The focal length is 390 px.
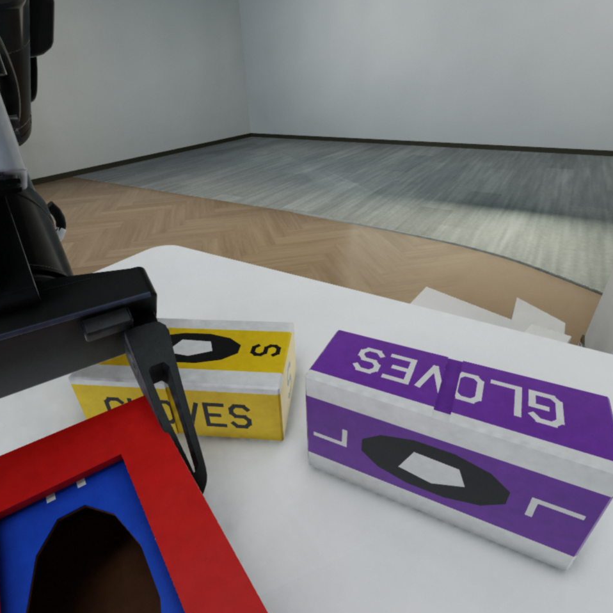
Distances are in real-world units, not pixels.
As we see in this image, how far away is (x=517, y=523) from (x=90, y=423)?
0.187 metres

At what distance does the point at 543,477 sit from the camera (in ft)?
0.512

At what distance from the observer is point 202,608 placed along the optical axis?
0.103m

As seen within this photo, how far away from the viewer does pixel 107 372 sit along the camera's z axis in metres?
0.230

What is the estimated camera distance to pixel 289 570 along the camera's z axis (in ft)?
0.583

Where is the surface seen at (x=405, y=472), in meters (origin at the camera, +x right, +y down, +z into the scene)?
(0.048, 0.081, 0.190)

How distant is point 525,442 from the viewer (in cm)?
15.3

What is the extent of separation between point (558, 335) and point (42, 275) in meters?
1.236

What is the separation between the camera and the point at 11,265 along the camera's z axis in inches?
5.44

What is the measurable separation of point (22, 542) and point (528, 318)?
5.477ft

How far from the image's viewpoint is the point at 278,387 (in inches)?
8.54

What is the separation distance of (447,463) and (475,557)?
4.9 centimetres

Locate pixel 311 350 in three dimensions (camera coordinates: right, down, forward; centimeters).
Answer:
(0.4, 3.6, 31.8)

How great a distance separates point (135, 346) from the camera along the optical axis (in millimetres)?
160

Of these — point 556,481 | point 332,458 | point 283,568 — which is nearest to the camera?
point 556,481

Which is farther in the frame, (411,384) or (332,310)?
(332,310)

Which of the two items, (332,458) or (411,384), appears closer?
(411,384)
